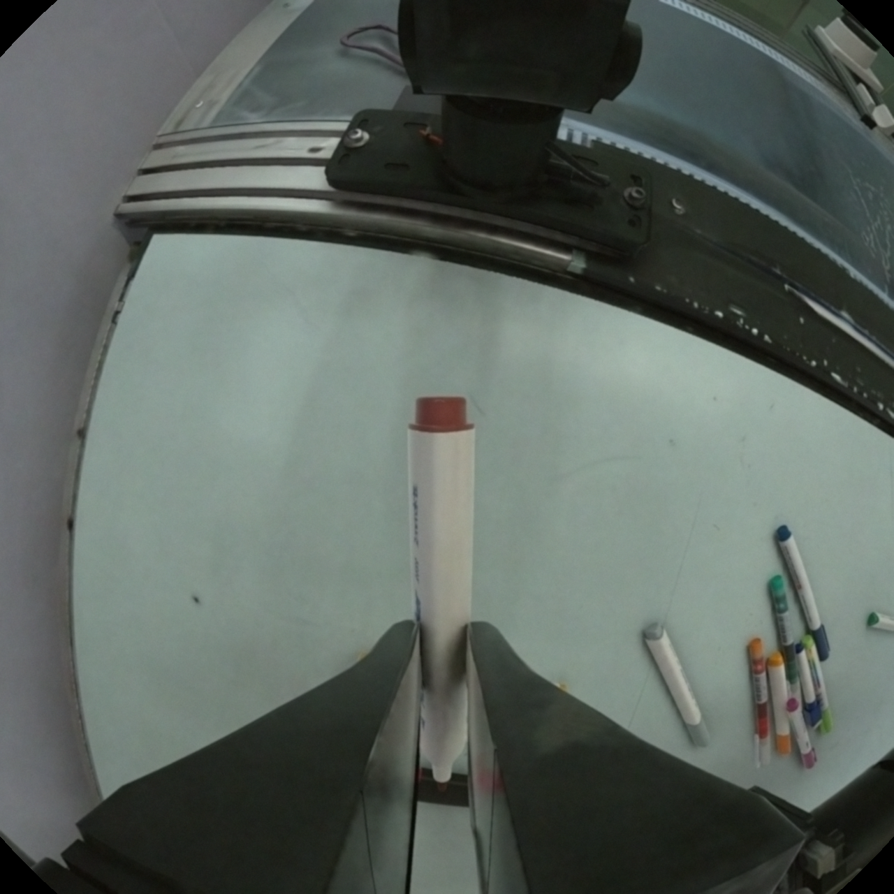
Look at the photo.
Q1. how much the gripper must go left-right, up-down and front-back for touching the pen at pixel x=759, y=661? A rough figure will do.
A1. right by 22 centimetres, then down by 8 centimetres, then forward by 12 centimetres

